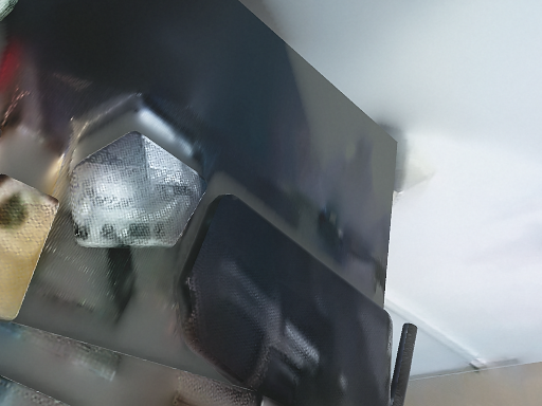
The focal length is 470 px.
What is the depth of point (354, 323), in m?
0.326
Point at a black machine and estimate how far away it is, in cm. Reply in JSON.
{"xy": [311, 355], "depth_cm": 29.1}
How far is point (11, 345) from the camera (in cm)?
19.6
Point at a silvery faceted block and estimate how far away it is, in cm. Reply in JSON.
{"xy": [134, 182], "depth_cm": 26.6}
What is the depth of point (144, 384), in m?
0.223
